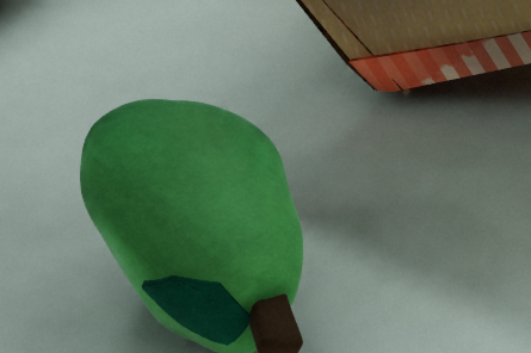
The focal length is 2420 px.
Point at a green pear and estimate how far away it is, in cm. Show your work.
Location: (196, 167)
Opposite edges: (191, 101), (191, 340)
Size in pixels = 340 - 101 = 239 px
Real size ~ 7.1 cm
Distance from the camera = focal length * real size / size in pixels = 2420 * 7.1 / 239 = 71.9 cm
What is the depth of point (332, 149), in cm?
80.8
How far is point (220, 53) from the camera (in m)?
0.875
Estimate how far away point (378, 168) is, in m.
0.794
